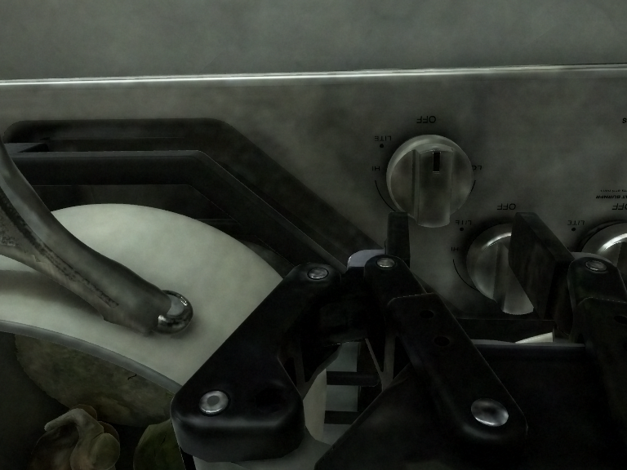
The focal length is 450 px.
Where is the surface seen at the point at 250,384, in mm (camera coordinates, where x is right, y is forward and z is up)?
(-12, 87, -29)

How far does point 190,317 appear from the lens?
149 millimetres

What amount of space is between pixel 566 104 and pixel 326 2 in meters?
0.134

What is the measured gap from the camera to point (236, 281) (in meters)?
0.186

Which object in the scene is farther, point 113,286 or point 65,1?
point 65,1

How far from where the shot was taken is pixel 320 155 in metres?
0.251

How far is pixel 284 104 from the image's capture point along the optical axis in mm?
243

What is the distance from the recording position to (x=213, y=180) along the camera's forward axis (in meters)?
0.225

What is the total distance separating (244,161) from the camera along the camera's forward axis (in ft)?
0.905

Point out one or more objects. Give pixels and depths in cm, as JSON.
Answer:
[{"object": "flat round food", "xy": [86, 380], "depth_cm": 27.8}, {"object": "hob grate", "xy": [95, 167], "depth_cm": 23.0}]

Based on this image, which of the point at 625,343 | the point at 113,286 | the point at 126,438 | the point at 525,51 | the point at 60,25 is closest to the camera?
the point at 625,343

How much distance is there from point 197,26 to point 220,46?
15mm

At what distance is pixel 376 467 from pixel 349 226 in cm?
19.9

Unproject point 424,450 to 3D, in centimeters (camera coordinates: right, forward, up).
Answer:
(1.9, 7.4, -3.6)

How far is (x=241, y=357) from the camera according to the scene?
0.306 ft

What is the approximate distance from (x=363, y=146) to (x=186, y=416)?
0.191 meters

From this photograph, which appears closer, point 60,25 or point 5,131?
point 60,25

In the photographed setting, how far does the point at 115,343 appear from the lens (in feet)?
0.437
